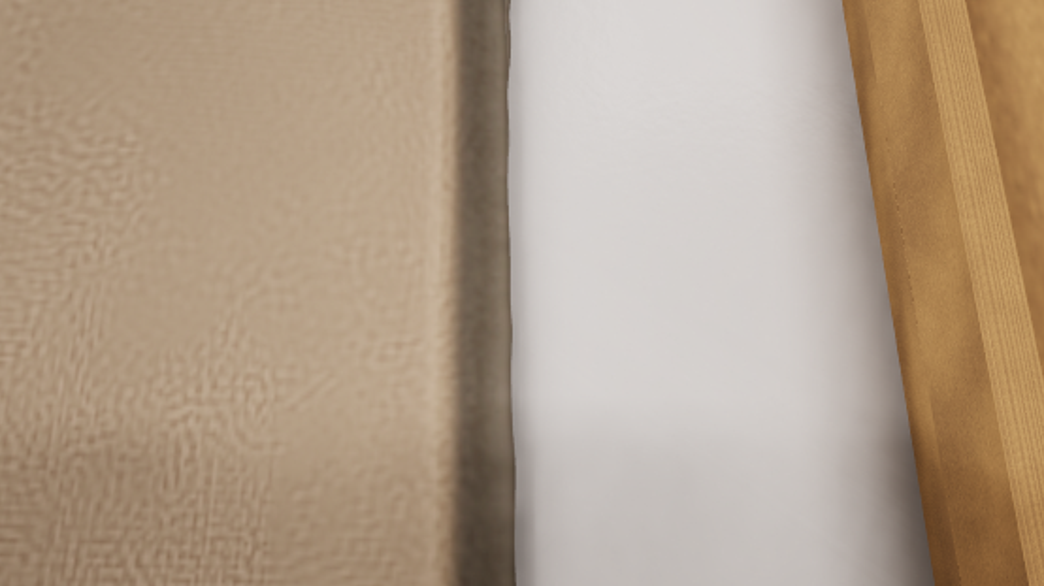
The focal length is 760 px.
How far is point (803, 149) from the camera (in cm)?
15.2
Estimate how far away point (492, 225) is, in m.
0.14
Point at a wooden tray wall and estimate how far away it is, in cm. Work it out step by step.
Position in the image: (960, 336)
Endpoints: (906, 256), (1013, 238)
Apparent size = sqrt((1013 - 906)^2 + (256 - 238)^2) = 109 px
Actual size ≈ 1.8 cm
Depth = focal length * actual size / apparent size = 760 * 1.8 / 109 = 12.6 cm
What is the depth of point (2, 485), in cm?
13.2
